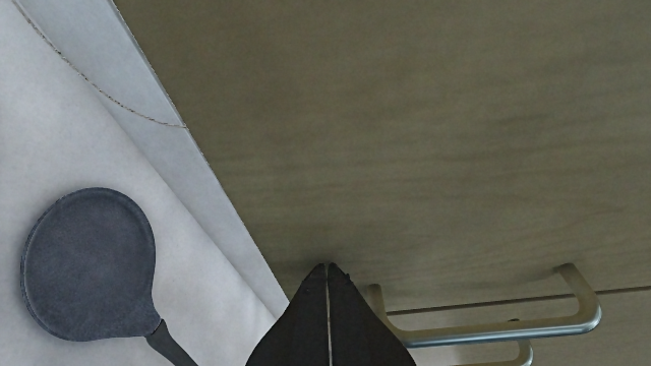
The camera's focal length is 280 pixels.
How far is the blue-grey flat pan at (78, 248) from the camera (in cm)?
39.1
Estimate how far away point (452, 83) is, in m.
0.074
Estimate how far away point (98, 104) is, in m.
0.440
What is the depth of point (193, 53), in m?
0.066
